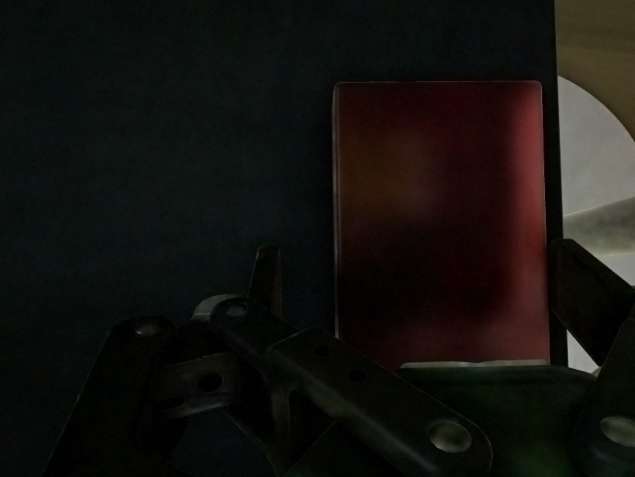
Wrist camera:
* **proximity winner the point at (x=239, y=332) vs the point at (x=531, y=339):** the point at (x=239, y=332)
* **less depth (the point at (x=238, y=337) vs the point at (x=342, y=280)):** the point at (x=238, y=337)
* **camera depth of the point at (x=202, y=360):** 107 mm
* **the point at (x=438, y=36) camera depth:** 183 mm
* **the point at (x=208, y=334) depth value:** 113 mm
